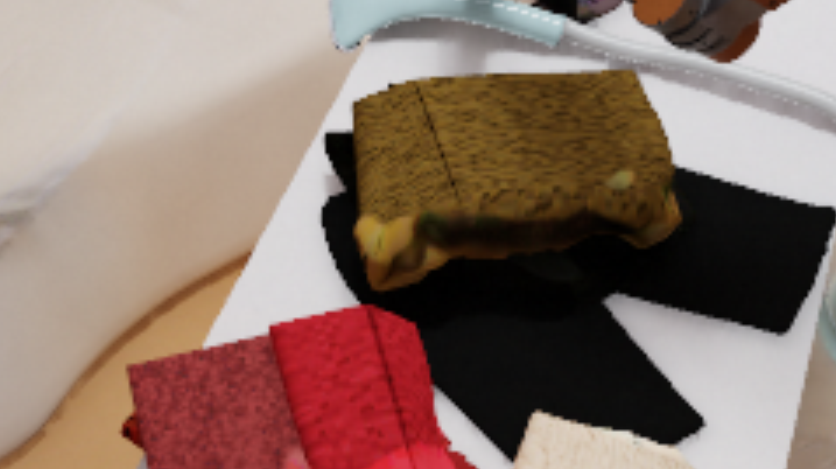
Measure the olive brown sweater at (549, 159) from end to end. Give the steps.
Real size ≈ 33.2 cm
Edges: (357, 191), (667, 140)
Size in the image = √((667 − 357)² + (191 − 140)²) = 314 px
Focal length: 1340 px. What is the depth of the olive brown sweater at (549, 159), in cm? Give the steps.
Depth = focal length × real size ÷ size in the image = 1340 × 33.2 ÷ 314 = 141.7 cm
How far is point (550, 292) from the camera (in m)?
1.43
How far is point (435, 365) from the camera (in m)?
1.38
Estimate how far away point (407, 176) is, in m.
1.37
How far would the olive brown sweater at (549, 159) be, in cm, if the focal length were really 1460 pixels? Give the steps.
Depth = focal length × real size ÷ size in the image = 1460 × 33.2 ÷ 314 = 154.4 cm
